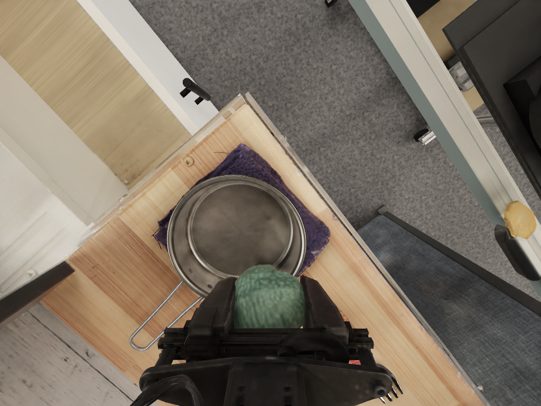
[request] Taking depth into account, what's the distance between pixel (x=322, y=94) and the silver vessel at (x=224, y=207)?
[reply] 66.2cm.
[request] Pixel (x=313, y=203) or pixel (x=320, y=158), which one's closer?
[reply] Pixel (x=313, y=203).
[request] How far into the scene is pixel (x=534, y=13), counting from the camera?
[reply] 18.5cm.
